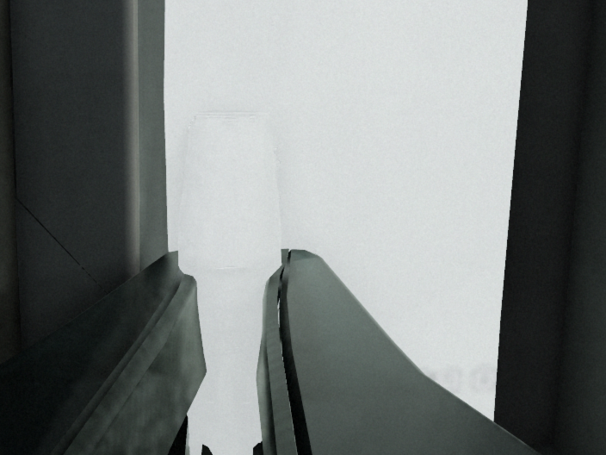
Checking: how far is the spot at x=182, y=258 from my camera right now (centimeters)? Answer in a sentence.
The estimated depth of the spot at x=182, y=258 from the camera is 7.3 cm.

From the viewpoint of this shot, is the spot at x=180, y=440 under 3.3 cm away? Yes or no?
no

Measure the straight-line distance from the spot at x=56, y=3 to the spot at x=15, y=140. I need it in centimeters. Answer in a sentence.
The Euclidean distance from the spot at x=56, y=3 to the spot at x=15, y=140 measures 1.4 cm.

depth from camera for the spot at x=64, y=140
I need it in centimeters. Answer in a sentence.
Measured from the camera, the spot at x=64, y=140 is 7.8 cm away.

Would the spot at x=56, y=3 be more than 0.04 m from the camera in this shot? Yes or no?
yes

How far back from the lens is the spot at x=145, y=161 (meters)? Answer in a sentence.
The depth of the spot at x=145, y=161 is 0.086 m.

